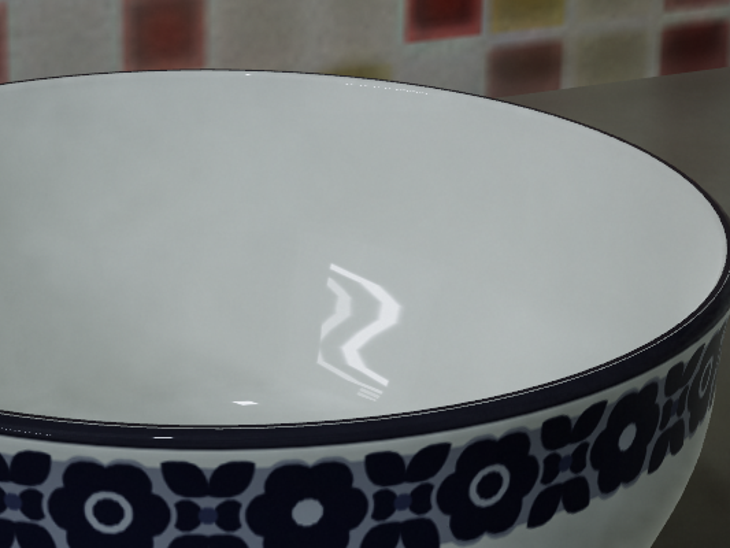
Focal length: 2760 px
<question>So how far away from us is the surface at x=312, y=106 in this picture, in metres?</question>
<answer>0.473</answer>
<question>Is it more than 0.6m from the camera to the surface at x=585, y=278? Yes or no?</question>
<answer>No</answer>
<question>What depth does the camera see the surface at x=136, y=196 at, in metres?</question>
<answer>0.476</answer>
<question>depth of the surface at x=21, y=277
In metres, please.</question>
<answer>0.469</answer>
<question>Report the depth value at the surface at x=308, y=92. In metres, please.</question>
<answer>0.473</answer>
